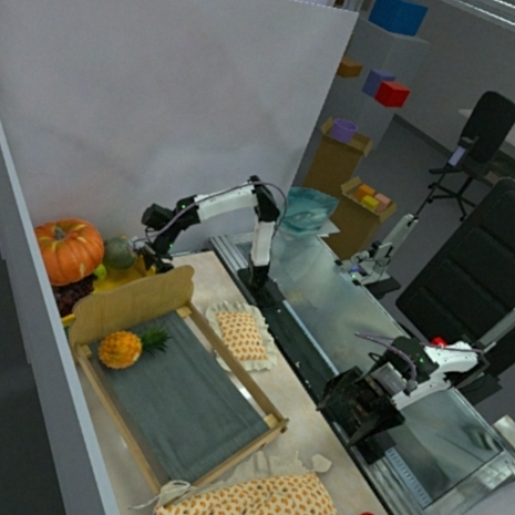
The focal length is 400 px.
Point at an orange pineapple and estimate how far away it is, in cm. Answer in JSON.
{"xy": [123, 353], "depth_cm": 101.6}
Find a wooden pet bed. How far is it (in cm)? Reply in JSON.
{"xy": [174, 420], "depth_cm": 101.5}
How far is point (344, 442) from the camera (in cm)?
118.1
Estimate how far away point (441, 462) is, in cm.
120.4
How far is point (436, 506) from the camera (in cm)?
110.9
